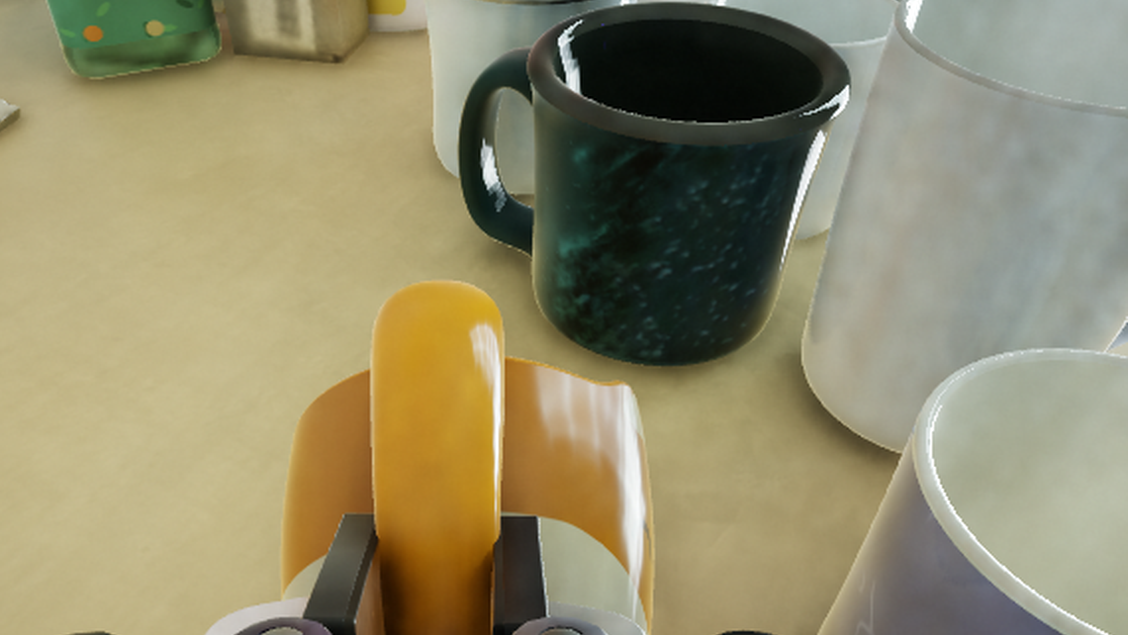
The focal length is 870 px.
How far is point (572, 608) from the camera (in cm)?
11.6
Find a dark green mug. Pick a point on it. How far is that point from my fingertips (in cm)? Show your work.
Where the fingertips would meet: at (443, 571), depth: about 14.3 cm
Dark green mug: at (626, 105), depth: about 33.2 cm
Forward = object depth - fingertip depth = 33.2 - 14.3 = 18.9 cm
Right of the fingertips: about 5.8 cm
Down from the fingertips: about -14.9 cm
Total distance = sqrt(forward^2 + right^2 + down^2) = sqrt(18.9^2 + 5.8^2 + (-14.9)^2) = 24.8 cm
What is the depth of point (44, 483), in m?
0.278
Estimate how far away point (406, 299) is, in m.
0.140
